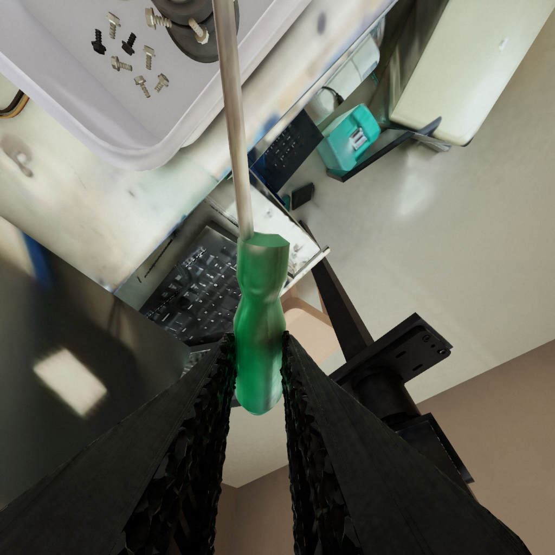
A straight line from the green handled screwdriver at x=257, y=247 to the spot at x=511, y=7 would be 95.8 cm long.
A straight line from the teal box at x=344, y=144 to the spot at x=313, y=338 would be 62.2 cm long.
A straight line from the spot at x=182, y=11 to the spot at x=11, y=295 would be 22.4 cm long.
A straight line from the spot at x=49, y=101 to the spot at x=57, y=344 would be 17.0 cm long.
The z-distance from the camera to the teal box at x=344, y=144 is 65.8 cm.
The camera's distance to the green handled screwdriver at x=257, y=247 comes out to 7.2 cm.
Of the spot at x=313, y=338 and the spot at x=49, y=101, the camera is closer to the spot at x=49, y=101.
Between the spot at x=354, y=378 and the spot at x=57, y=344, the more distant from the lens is the spot at x=354, y=378.
